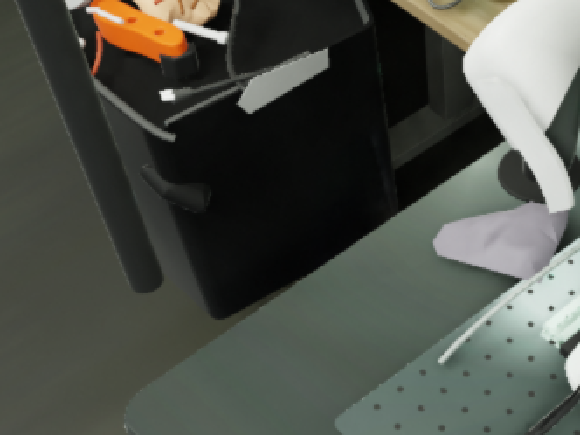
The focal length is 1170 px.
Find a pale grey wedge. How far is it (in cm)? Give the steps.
Location: (486, 238)
Opposite edges: (455, 221), (557, 247)
Apparent size = √((557 − 455)² + (247 − 221)²) = 105 px
Actual size ≈ 10.3 cm
Distance from the camera = focal length × actual size ÷ apparent size = 1170 × 10.3 ÷ 105 = 114.8 cm
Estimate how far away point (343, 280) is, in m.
1.067
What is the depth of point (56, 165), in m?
2.229
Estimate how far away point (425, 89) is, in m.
2.312
